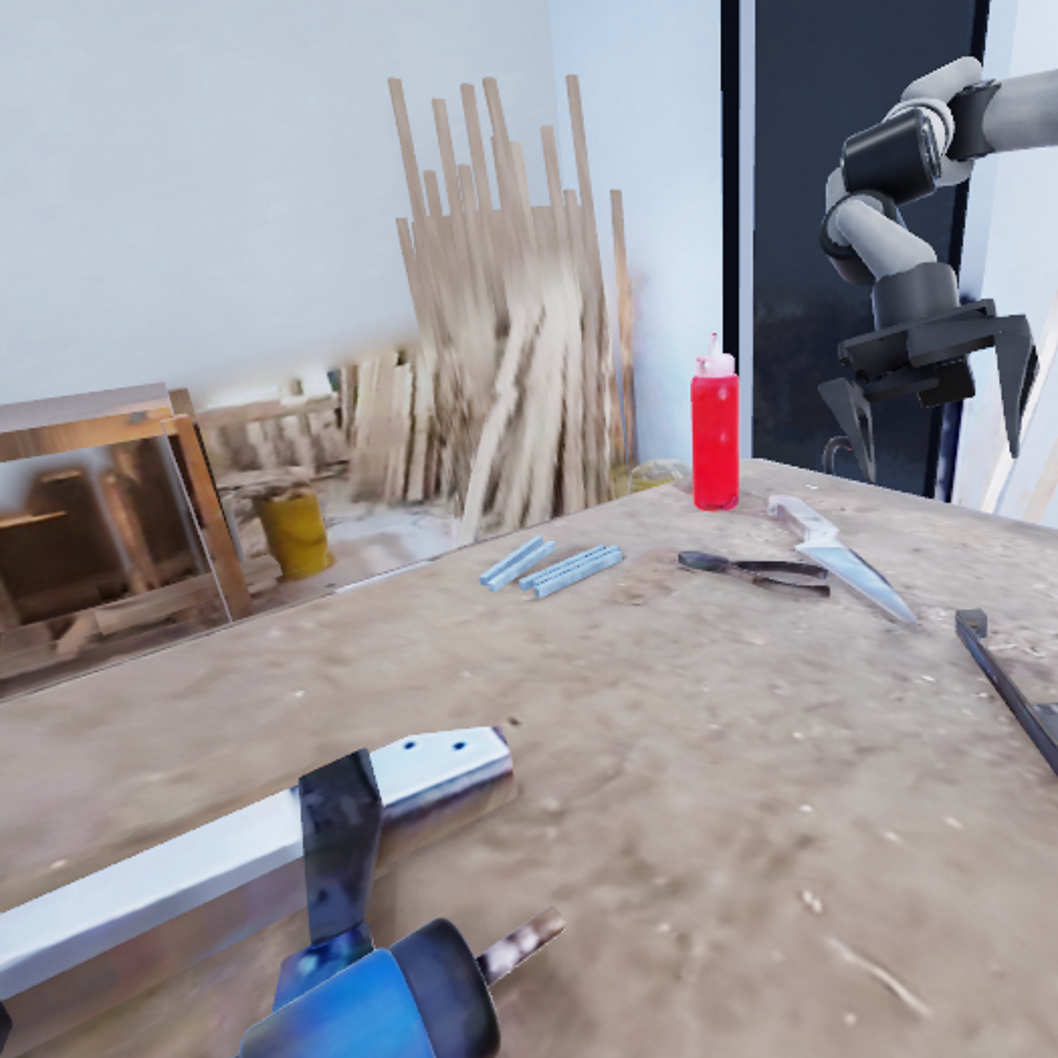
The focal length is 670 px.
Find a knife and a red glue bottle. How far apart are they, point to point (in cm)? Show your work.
Knife: pixel (867, 580), depth: about 62.1 cm
Red glue bottle: pixel (709, 402), depth: about 77.8 cm
Gap across the image: about 22.3 cm
Depth gap = 77.8 - 62.1 = 15.7 cm
Distance = sqrt(gap across the image^2 + depth gap^2) = sqrt(22.3^2 + 15.7^2) = 27.3 cm
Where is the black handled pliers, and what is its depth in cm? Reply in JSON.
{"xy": [709, 562], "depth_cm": 67.6}
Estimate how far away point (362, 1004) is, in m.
0.244
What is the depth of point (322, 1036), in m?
0.235
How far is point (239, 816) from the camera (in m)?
0.375
